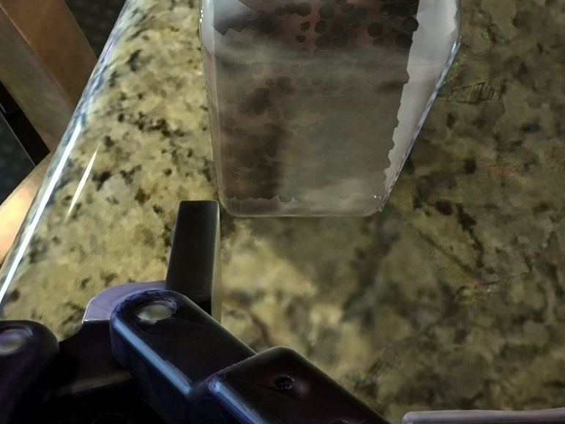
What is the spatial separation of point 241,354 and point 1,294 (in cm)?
18.6

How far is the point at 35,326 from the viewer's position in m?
0.110

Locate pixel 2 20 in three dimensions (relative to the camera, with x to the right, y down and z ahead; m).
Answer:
(-0.126, -0.086, 0.378)

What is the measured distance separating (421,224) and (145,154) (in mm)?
96

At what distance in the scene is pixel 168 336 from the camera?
107 millimetres

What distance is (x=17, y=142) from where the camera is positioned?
1.295 metres

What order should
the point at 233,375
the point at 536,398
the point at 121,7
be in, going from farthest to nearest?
the point at 121,7 → the point at 536,398 → the point at 233,375

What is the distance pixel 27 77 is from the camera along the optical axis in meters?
0.434

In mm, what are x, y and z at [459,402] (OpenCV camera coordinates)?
(55, 59, 259)

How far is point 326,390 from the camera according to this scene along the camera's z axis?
0.293 feet

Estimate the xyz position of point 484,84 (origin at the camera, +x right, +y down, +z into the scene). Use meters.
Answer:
(0.072, -0.045, 0.294)

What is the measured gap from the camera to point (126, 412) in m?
0.111

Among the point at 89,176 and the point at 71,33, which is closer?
the point at 89,176

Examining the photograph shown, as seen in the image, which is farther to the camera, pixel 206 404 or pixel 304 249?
pixel 304 249

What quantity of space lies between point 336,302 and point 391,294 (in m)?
0.018

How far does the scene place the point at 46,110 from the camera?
0.472m

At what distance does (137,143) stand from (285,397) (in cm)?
20.4

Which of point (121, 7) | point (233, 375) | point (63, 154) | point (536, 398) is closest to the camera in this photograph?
point (233, 375)

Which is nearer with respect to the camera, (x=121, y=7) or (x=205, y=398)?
(x=205, y=398)

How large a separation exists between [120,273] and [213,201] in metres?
0.123

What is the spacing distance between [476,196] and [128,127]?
121 mm

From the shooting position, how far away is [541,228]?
278mm

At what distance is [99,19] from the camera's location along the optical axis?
4.484 feet
